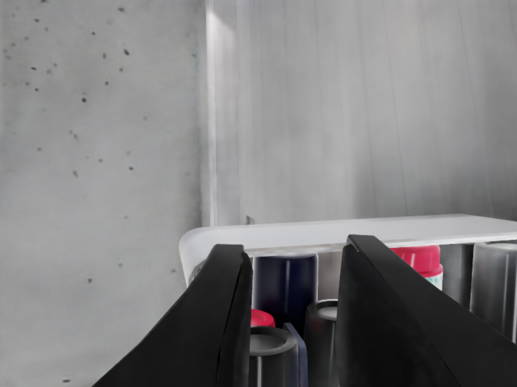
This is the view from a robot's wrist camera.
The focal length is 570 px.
Should the arm shift up or down, in the image from its camera, to be aimed at the spot at pixel [482, 294]?
Down
How far would the fingers have to move in a straight line to touch the spot at pixel [274, 224]?
0.044 metres
In which direction and by how much should the end effector translate sideways to align with the spot at pixel [314, 179]?
Right: 0.019 metres
how much left or right till im lined up with the spot at pixel [482, 294]
Right: 0.043 metres
